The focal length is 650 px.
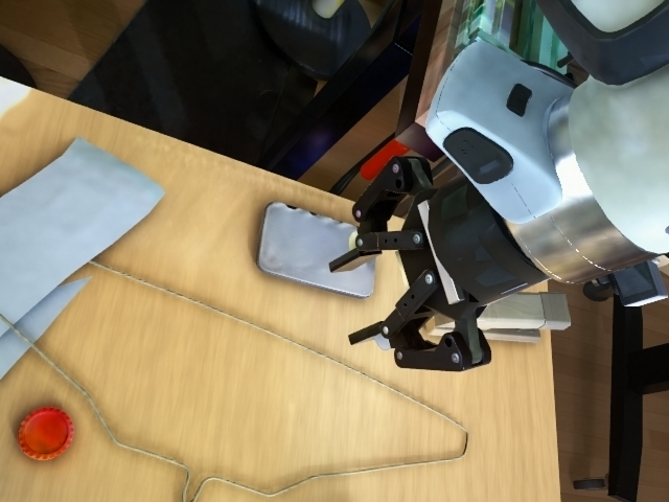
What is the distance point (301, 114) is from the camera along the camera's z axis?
1.16 metres

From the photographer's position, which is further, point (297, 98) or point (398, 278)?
point (297, 98)

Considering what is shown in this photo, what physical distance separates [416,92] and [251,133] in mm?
873

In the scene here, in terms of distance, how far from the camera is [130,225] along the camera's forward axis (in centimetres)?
48.2

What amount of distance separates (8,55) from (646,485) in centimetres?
185.0

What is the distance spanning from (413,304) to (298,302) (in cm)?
16.2

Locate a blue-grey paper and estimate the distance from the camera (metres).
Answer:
(77, 186), 0.470 metres

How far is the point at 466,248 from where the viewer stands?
339 millimetres

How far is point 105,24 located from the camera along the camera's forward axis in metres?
1.40

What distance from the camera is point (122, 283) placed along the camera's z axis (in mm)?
472

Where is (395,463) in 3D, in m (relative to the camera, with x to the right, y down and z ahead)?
(0.050, 0.175, 0.534)

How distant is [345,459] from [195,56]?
1.19 metres

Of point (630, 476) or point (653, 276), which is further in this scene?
point (630, 476)

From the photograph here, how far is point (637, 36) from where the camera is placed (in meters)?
0.24

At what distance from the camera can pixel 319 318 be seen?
21.43 inches

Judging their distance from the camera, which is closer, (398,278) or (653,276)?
(653,276)

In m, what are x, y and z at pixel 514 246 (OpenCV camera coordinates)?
(0.090, -0.002, 0.323)

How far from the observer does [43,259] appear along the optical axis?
0.44 metres
